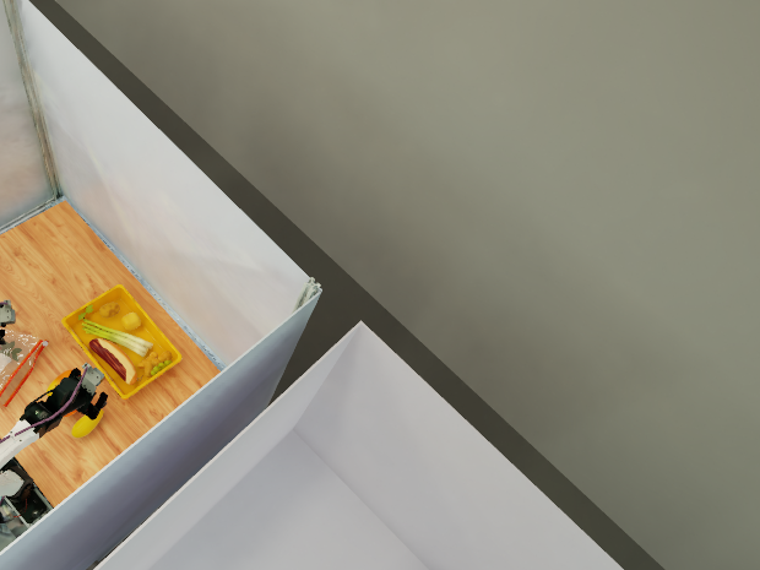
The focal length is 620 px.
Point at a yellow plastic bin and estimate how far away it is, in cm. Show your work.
Location: (128, 307)
Opposite edges: (90, 300), (153, 379)
Size in the image = √((153 − 90)² + (379 − 300)²) = 101 px
Physical size ≈ 37.2 cm
Distance = focal length × physical size ÷ size in the image = 620 × 37.2 ÷ 101 = 228.4 cm
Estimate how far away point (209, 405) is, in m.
1.48
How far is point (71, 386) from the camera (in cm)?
175.0
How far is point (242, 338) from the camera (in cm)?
205.7
